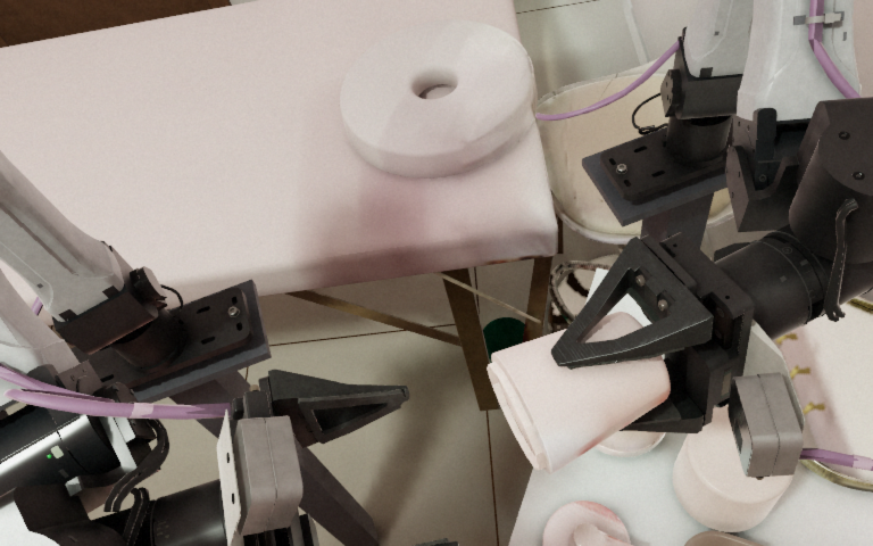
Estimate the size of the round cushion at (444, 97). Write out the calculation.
Actual size ≈ 29.5 cm
Edges: (343, 122), (534, 75)
Apparent size = √((534 - 343)² + (122 - 75)²) = 197 px
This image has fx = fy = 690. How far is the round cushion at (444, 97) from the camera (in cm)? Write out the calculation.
Depth = focal length × actual size / apparent size = 690 × 29.5 / 197 = 103.3 cm
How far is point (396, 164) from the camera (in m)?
1.016
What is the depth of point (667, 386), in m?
0.389
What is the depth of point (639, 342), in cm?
36.2
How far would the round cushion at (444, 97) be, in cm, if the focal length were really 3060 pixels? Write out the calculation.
Depth = focal length × actual size / apparent size = 3060 × 29.5 / 197 = 458.2 cm
